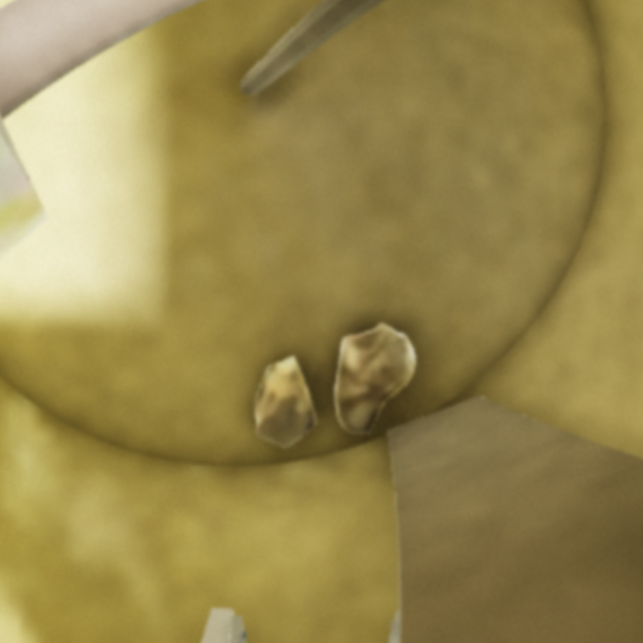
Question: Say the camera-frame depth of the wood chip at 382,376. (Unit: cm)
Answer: 14.4 cm

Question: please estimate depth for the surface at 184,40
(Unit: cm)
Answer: 10.4 cm

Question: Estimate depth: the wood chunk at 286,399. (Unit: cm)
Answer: 14.6 cm

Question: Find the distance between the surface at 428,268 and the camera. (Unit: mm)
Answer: 145 mm

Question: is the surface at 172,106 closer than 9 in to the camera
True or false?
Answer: True

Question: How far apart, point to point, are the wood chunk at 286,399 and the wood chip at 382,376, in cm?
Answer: 3.3 cm

